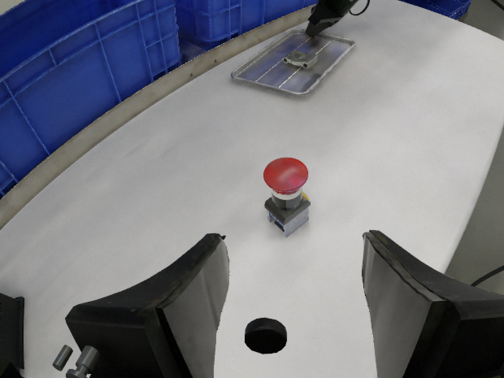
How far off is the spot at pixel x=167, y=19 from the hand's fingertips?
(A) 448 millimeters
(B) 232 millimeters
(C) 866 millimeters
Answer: A
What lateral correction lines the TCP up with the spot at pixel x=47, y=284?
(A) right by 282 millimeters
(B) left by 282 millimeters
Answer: B
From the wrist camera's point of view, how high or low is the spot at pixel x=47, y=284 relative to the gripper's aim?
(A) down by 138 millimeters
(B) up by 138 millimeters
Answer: A
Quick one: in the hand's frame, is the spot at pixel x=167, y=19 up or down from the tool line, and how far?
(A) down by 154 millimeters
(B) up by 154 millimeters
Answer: B
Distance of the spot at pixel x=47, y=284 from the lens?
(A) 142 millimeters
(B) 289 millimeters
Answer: B
